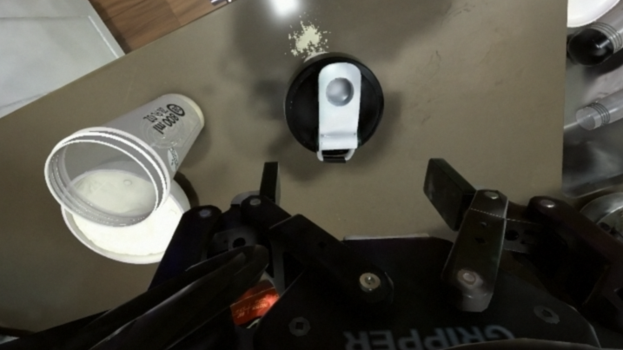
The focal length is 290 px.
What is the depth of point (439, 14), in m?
0.36
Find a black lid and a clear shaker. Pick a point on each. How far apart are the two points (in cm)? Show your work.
Black lid: at (316, 110), depth ~ 25.6 cm
Clear shaker: at (115, 177), depth ~ 31.5 cm
Offset across the image ~ 22.4 cm
Depth offset = 31.5 - 25.6 = 5.9 cm
Total distance = sqrt(offset across the image**2 + depth offset**2) = sqrt(22.4**2 + 5.9**2) = 23.2 cm
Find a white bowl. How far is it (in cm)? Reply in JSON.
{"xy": [77, 231], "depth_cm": 41.9}
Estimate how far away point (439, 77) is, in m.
0.40
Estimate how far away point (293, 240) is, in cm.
8.8
